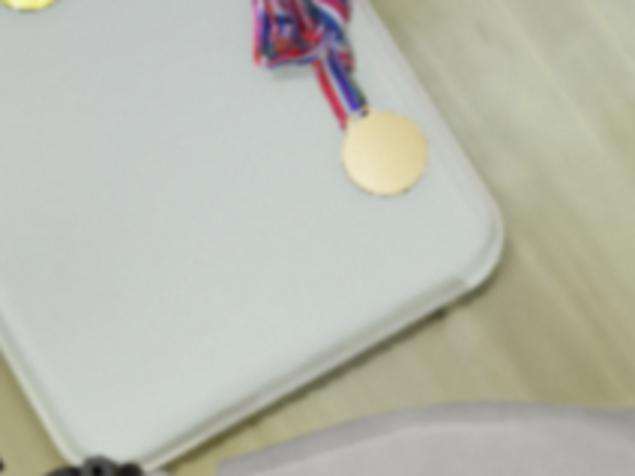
Question: What distance is the white tray at x=91, y=208 from the camera at (inches)?
Answer: Around 40.0 in.

Question: The spot at x=408, y=193 or the spot at x=336, y=462: which one is farther away from the camera?
Answer: The spot at x=408, y=193 is the farther one.

Question: What's the range from the camera to the spot at x=447, y=157 (inches)?
Answer: Depth: 40.2 in.

Question: What's the camera depth reading for the bronze medal at x=375, y=139 (inches)?
Answer: It's 40.3 in away.

